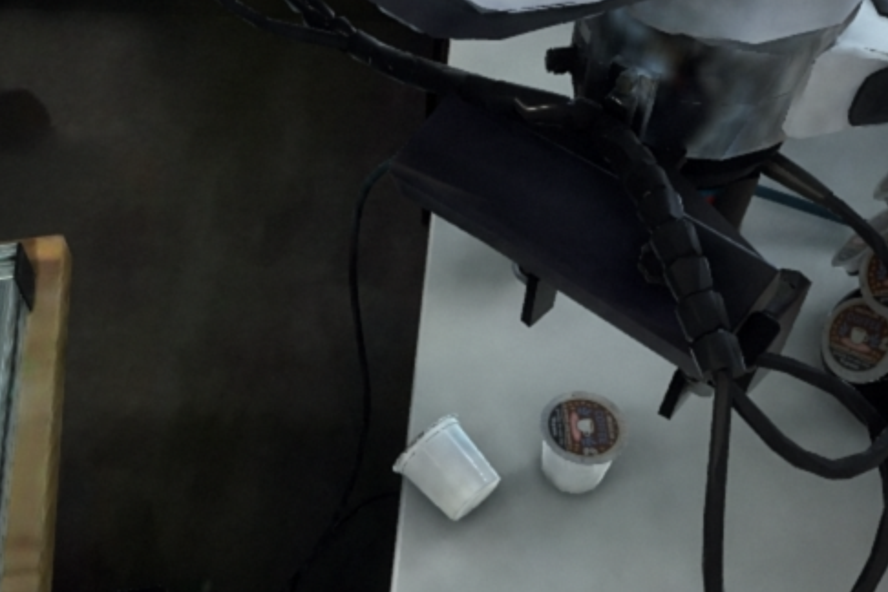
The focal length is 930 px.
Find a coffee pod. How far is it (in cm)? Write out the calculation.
Location: (569, 443)
Edges: (584, 391), (584, 491)
Size in pixels = 491 - 391 = 100 px
Physical size: about 5.9 cm
Distance from the camera = focal length * physical size / size in pixels = 930 * 5.9 / 100 = 54.9 cm
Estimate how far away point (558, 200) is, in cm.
31.2
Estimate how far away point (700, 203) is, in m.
0.304
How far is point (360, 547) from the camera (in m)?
1.487
